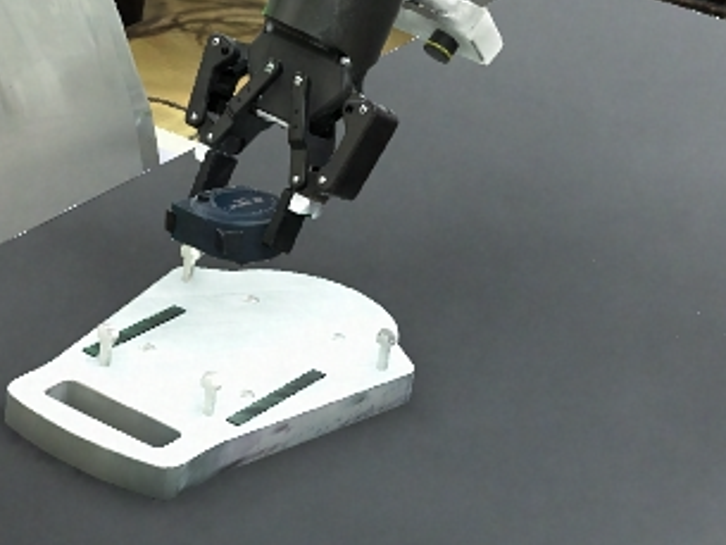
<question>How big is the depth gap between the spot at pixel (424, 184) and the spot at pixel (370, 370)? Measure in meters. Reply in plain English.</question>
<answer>by 0.34 m</answer>
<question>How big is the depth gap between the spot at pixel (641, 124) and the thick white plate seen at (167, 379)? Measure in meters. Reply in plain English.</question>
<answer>by 0.59 m</answer>
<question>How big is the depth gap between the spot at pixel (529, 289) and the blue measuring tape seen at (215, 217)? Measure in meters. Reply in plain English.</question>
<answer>by 0.26 m</answer>
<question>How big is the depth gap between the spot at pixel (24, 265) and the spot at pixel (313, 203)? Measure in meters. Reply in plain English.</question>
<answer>by 0.18 m</answer>
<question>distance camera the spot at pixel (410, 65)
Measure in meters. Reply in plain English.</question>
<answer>I'd say 1.84 m.</answer>
